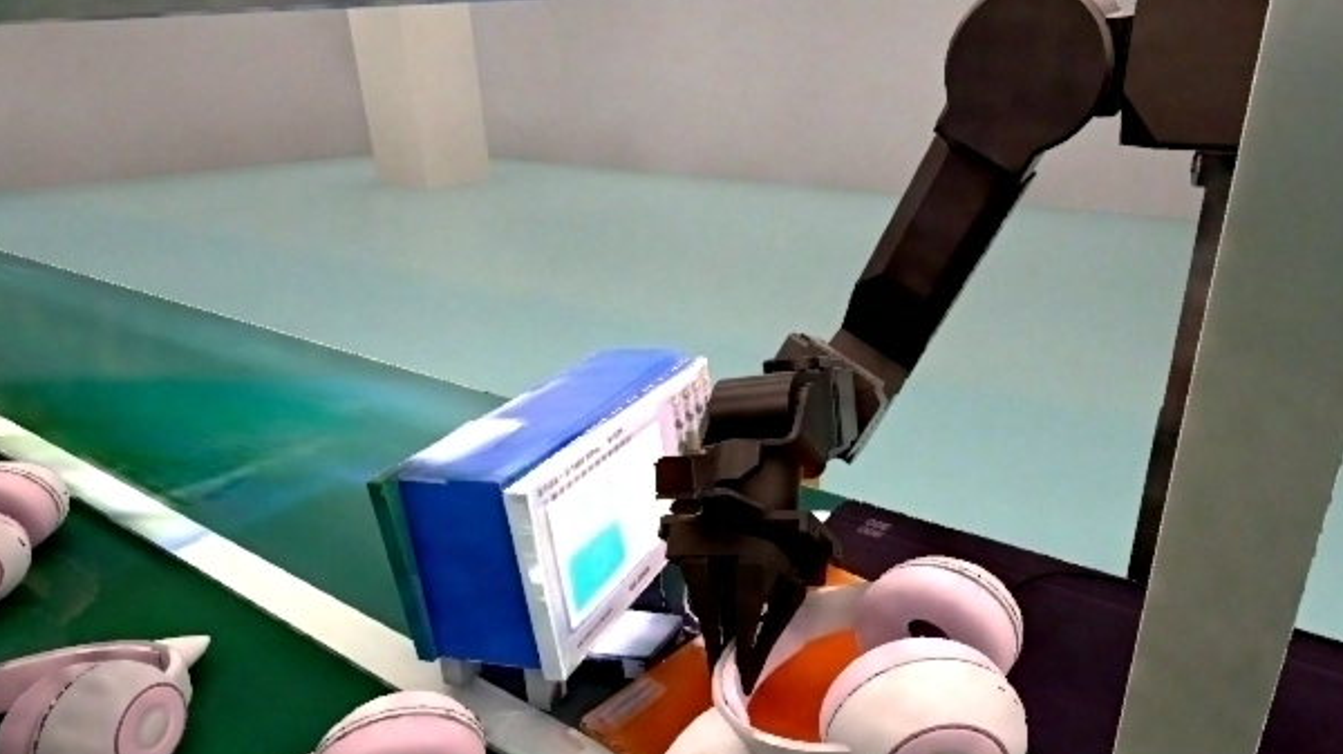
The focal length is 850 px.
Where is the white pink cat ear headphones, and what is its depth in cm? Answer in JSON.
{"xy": [945, 752], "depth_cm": 38.5}
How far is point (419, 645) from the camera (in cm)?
60.2
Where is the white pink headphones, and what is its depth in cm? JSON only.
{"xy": [110, 734], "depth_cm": 50.1}
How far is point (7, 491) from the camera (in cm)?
76.6
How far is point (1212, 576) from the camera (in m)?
0.267
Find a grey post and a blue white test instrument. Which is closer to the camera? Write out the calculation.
Grey post: at (1272, 439), depth ≈ 24.4 cm
Blue white test instrument: at (545, 585), depth ≈ 54.6 cm
Comparison: 24.4 < 54.6
Closer: grey post
